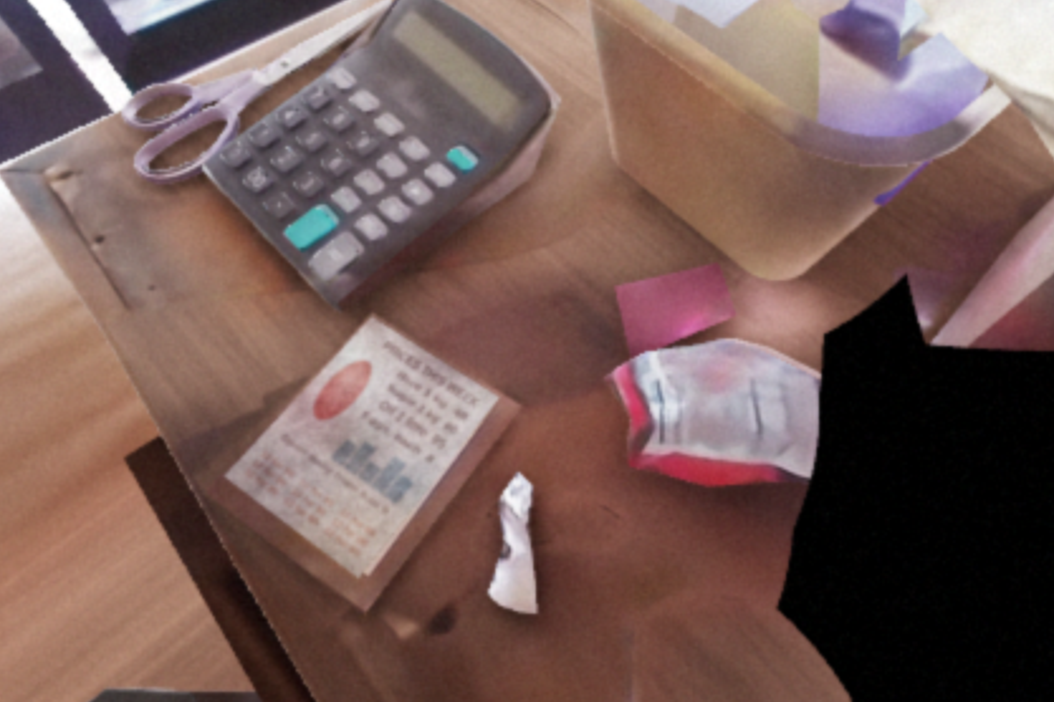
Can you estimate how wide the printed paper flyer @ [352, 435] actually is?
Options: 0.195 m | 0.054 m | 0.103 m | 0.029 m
0.103 m
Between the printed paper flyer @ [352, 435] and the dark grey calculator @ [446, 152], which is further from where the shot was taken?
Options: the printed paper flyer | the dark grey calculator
the dark grey calculator
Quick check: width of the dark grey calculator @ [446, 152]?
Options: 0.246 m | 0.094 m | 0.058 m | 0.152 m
0.152 m
